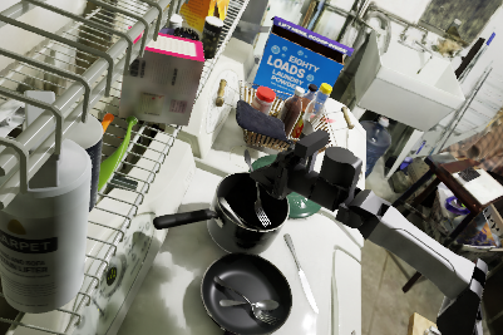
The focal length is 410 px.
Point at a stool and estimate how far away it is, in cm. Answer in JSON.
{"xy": [469, 218], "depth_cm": 206.8}
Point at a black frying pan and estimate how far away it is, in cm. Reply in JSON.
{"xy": [270, 280], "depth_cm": 96.8}
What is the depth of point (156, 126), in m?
1.994
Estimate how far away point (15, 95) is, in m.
0.165
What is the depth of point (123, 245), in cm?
78.1
